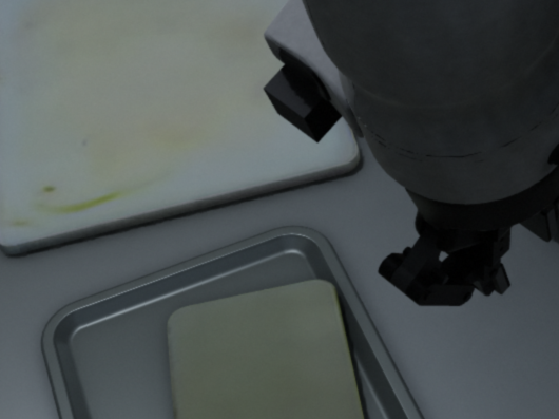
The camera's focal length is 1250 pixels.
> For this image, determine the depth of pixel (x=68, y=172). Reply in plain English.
Pixel (x=68, y=172) sits about 1055 mm away.
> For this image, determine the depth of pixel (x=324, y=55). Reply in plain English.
Pixel (x=324, y=55) sits about 505 mm away.
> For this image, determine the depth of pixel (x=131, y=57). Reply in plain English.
Pixel (x=131, y=57) sits about 1148 mm away.
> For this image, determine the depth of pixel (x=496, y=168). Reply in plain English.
Pixel (x=496, y=168) sits about 471 mm away.
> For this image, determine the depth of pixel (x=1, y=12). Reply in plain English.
Pixel (x=1, y=12) sits about 1231 mm away.
